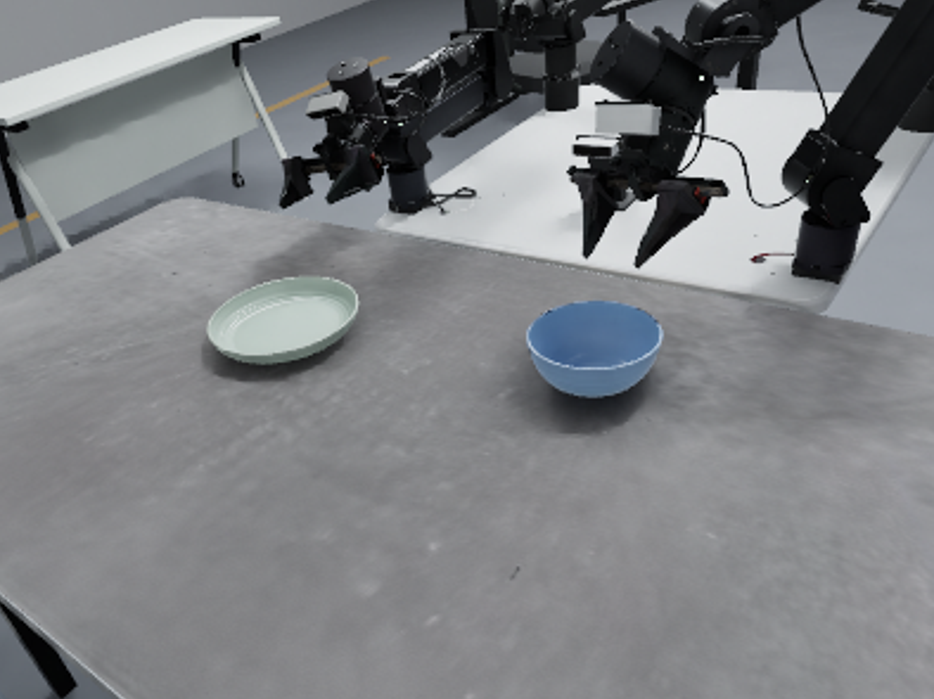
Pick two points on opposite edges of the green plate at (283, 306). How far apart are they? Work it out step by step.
Actual size ≈ 19.7 cm
Opposite edges: (209, 335), (357, 305)
Size in pixels = √((357 − 209)² + (335 − 305)²) = 151 px
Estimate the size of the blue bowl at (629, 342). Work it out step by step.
Actual size ≈ 13.2 cm
Opposite edges: (529, 349), (658, 349)
Size in pixels = 658 − 529 = 129 px
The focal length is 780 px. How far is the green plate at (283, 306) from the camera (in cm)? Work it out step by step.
Distance from the camera = focal length × actual size / size in pixels = 780 × 19.7 / 151 = 101.8 cm
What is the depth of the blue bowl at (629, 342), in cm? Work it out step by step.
Distance from the camera = focal length × actual size / size in pixels = 780 × 13.2 / 129 = 79.8 cm
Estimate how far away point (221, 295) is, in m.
1.150
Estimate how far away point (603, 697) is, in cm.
54.0
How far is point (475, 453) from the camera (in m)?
0.770
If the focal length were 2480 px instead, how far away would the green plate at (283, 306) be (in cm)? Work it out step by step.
Distance from the camera = focal length × actual size / size in pixels = 2480 × 19.7 / 151 = 323.5 cm
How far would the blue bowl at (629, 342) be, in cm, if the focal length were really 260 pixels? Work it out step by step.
Distance from the camera = focal length × actual size / size in pixels = 260 × 13.2 / 129 = 26.6 cm
